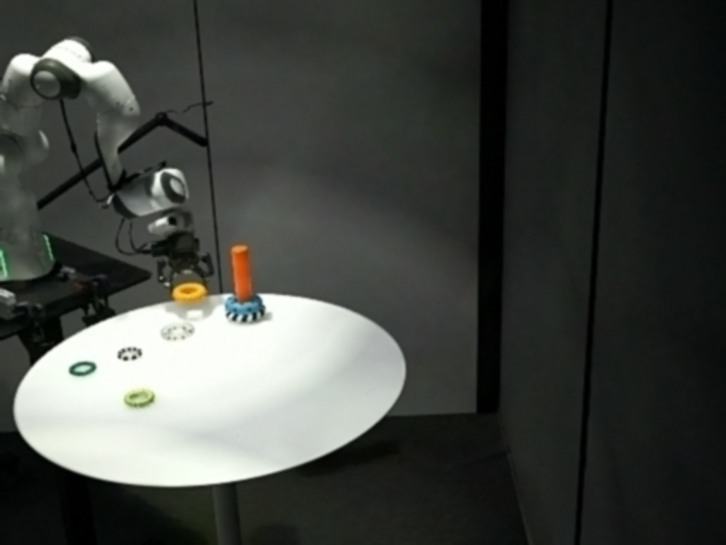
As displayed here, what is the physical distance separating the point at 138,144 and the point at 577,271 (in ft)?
6.18

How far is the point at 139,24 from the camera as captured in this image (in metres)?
3.75

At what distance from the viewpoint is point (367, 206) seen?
158.83 inches

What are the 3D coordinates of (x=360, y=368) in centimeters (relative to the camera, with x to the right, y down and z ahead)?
(-0.5, 22.7, 254.9)

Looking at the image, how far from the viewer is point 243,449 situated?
2.25 m

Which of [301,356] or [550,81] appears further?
[550,81]

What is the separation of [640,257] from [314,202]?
6.755 ft

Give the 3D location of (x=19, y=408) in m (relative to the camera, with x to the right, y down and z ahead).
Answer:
(-0.780, 0.307, 2.442)

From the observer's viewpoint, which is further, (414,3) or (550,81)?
(414,3)

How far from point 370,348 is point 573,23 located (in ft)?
3.09

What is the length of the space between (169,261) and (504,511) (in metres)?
1.61

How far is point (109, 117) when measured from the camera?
8.821 ft

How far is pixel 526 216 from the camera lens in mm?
3497

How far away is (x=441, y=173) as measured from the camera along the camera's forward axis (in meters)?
3.99

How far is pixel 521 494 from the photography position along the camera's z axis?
12.579ft

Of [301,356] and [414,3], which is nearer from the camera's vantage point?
[301,356]

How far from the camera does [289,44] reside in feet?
12.44
